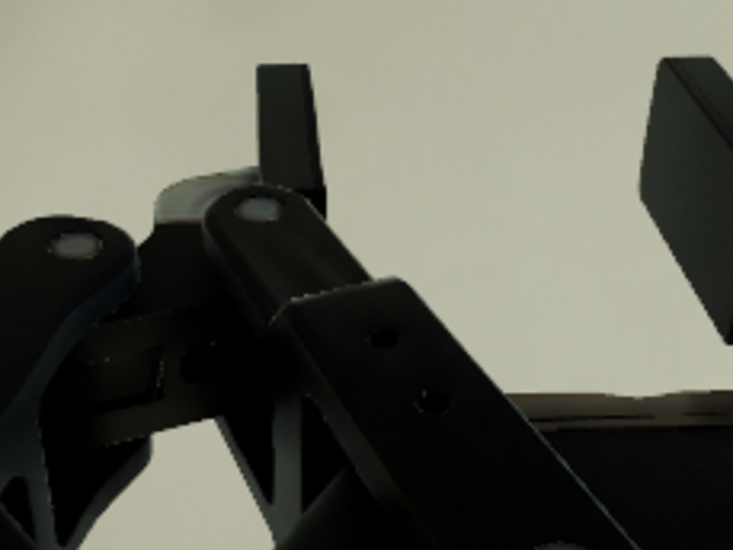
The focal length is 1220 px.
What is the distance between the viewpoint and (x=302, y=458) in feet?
0.347

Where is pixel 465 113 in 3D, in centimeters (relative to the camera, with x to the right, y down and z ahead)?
(3.2, -5.3, 40.4)

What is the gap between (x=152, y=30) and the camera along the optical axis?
0.395 meters

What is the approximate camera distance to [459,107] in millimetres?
403

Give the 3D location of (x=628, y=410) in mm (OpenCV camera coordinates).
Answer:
(21, 11, 103)

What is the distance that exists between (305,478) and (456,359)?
20mm

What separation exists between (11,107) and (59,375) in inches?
12.28

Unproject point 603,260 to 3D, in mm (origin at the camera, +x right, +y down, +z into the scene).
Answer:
(81, -5, 430)

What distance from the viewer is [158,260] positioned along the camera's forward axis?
0.124 metres

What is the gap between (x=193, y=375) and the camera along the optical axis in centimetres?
12.5

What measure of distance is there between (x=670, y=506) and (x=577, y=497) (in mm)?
14

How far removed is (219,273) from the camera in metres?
0.120

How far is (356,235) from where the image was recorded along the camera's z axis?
16.94 inches

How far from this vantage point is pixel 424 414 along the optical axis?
0.090 meters

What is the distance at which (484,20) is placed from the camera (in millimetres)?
388
